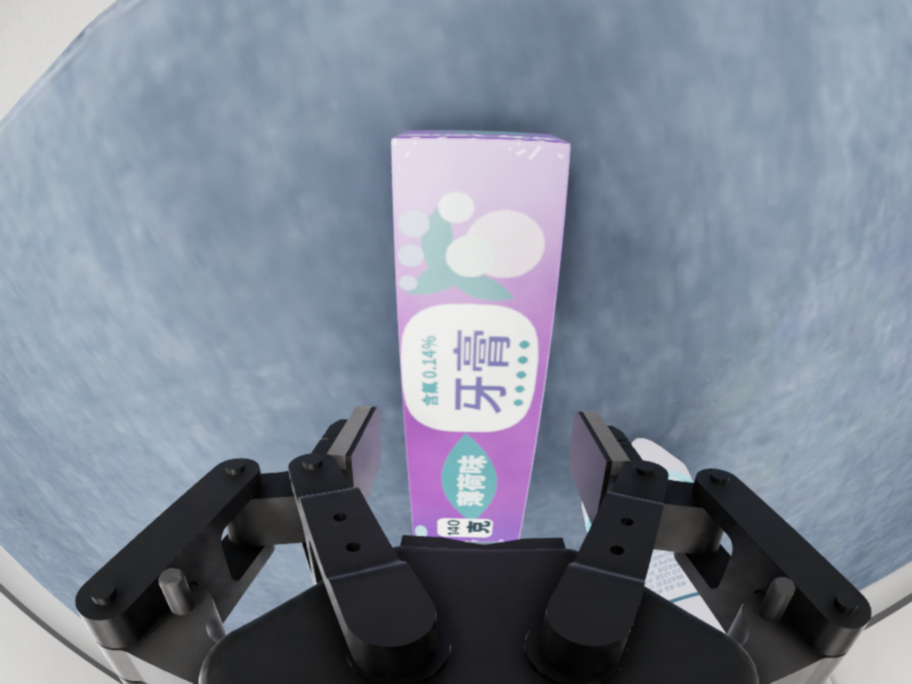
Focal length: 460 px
[request] Quick sanity check: is the purple toothpaste box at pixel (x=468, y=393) closer than 6 centimetres to the end effector tips?
[reply] Yes
[request] What's the sideways correction so the jaws line up with pixel (x=667, y=242)?
[reply] Right 8.0 centimetres
[request] On the wrist camera, does the arm need to shift up or down to be pointed dead at pixel (x=245, y=101)?
[reply] Up
[request] Straight-line distance, gripper fingertips to pixel (x=819, y=381)?
[reply] Approximately 21.2 centimetres
[request] Pixel (x=245, y=101), left or right of the fingertips, and how much?
[reply] Left 8.9 centimetres
[request] Pixel (x=667, y=242): still ahead of the fingertips after they advance 2 centimetres in the direction they face?
[reply] Yes
